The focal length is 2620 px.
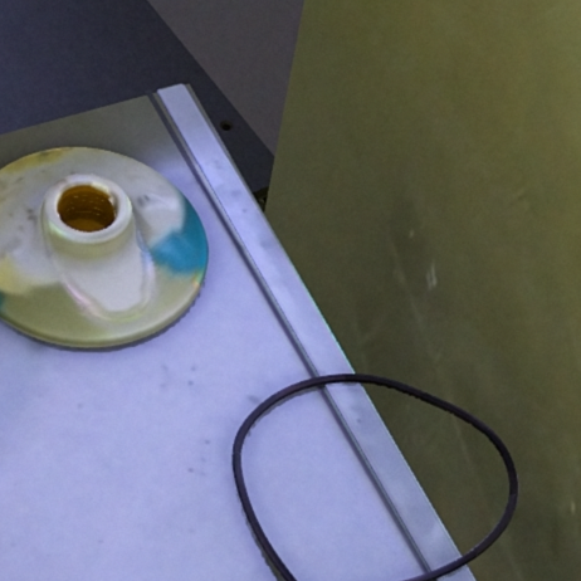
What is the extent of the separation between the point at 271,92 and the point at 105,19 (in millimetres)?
498

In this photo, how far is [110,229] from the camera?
1196 mm

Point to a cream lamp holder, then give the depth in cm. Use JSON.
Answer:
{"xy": [94, 230], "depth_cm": 122.3}

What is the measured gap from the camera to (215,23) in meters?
2.447

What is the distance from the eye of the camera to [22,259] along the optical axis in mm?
1203

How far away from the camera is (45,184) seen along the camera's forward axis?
1231 mm

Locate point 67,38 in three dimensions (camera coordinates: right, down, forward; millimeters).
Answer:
(-161, -181, 1904)

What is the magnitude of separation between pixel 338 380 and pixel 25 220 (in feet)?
0.534

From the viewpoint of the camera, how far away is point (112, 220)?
122.0cm

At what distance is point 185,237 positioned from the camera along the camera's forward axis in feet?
4.030

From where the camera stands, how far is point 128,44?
1.908 m

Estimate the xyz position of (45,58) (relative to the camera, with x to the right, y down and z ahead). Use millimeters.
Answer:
(-175, -165, 1890)

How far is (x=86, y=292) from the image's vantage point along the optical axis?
47.09 inches
